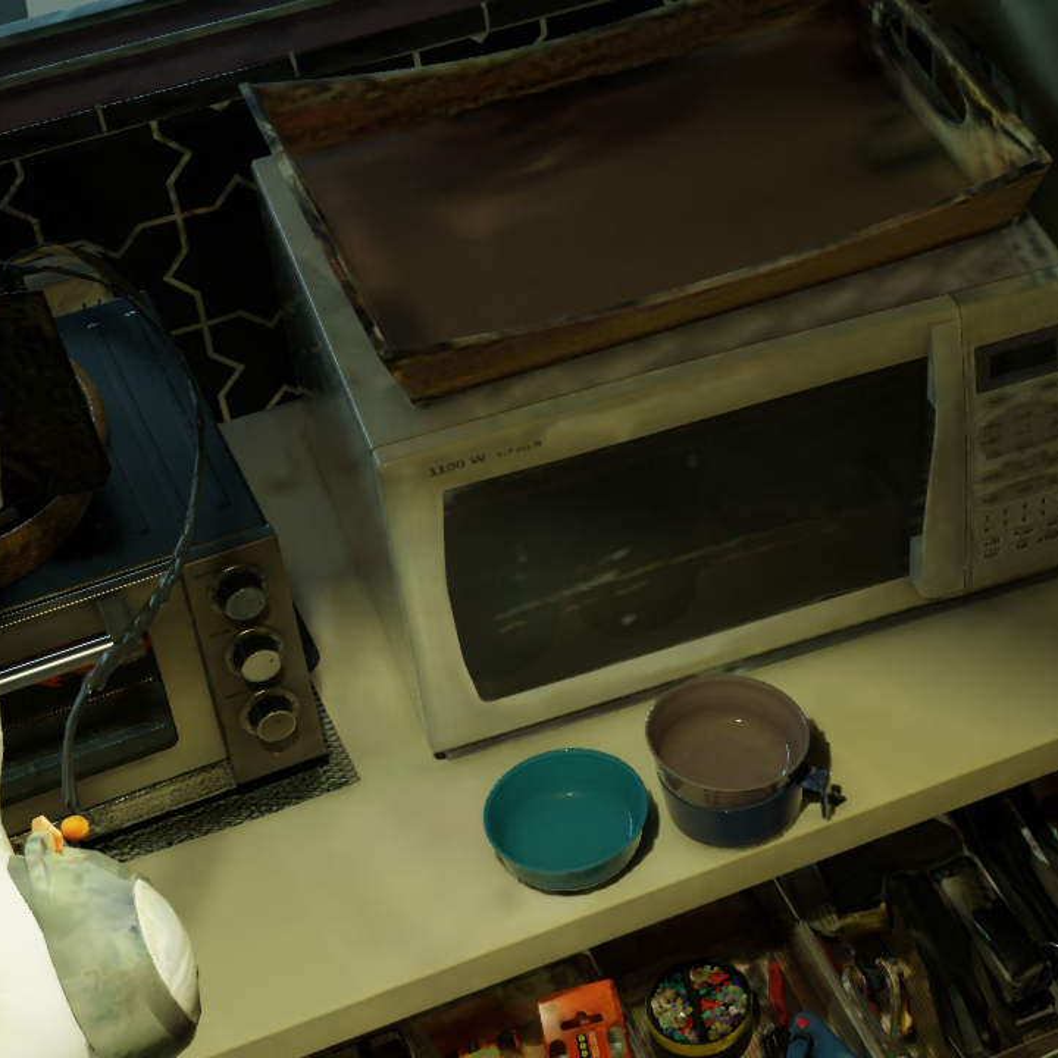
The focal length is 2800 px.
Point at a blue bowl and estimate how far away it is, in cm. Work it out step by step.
Pixel: (541, 816)
Edges: (483, 819), (646, 819)
Span in pixels = 646 − 483 = 163 px
True span ≈ 11.5 cm
Distance = focal length × true span ÷ span in pixels = 2800 × 11.5 ÷ 163 = 197.5 cm
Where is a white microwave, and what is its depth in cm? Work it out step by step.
Pixel: (728, 557)
Edges: (321, 469), (1057, 248)
Span in pixels = √((1057 − 321)² + (469 − 248)²) = 768 px
True span ≈ 56.9 cm
Distance = focal length × true span ÷ span in pixels = 2800 × 56.9 ÷ 768 = 207.4 cm
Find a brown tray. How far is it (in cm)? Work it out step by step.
Pixel: (795, 113)
Edges: (320, 247), (968, 58)
Span in pixels = √((968 − 320)² + (247 − 58)²) = 675 px
True span ≈ 50.0 cm
Distance = focal length × true span ÷ span in pixels = 2800 × 50.0 ÷ 675 = 207.4 cm
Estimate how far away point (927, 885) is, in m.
2.172
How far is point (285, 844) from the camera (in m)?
2.033
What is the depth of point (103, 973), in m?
1.246
